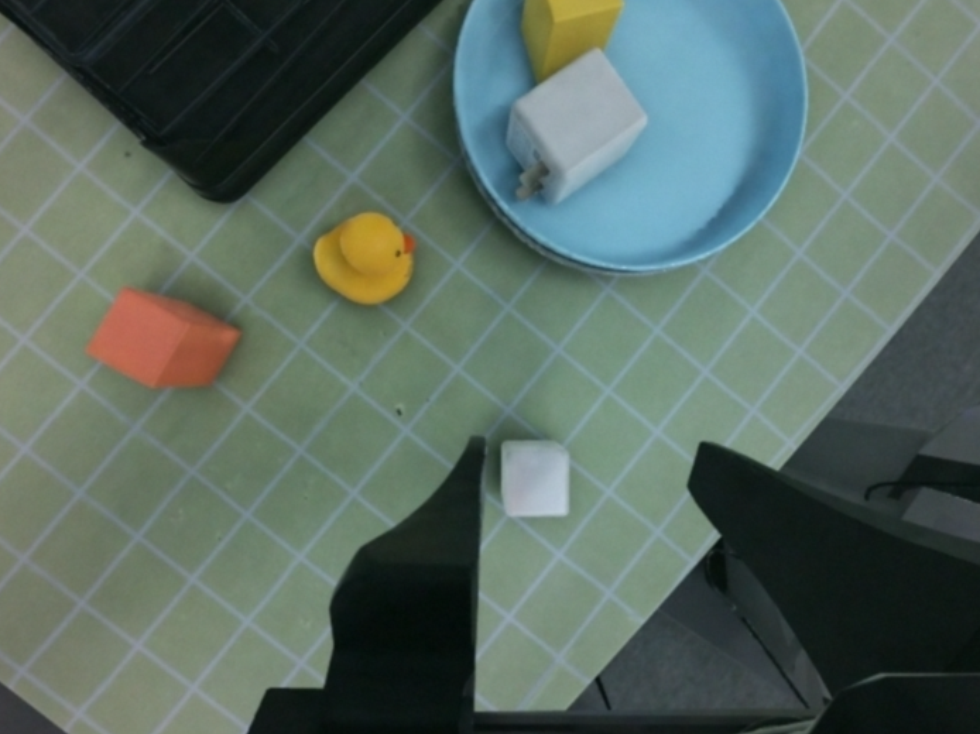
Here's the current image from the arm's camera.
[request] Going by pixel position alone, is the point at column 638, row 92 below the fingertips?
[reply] no
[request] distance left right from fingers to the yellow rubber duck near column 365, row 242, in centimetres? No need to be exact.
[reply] 9 centimetres left
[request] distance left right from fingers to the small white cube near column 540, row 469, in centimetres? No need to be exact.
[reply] 1 centimetre left
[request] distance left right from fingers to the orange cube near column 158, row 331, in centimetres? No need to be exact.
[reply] 19 centimetres left
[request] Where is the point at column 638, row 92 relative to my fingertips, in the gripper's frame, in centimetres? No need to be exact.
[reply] 5 centimetres right, 16 centimetres up and 12 centimetres forward
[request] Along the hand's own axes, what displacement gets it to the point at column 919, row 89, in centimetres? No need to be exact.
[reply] 24 centimetres right, 17 centimetres up and 15 centimetres forward
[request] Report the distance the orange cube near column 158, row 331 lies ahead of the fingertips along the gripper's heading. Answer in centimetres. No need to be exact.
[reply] 5 centimetres
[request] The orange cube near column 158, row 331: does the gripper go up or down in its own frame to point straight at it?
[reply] up
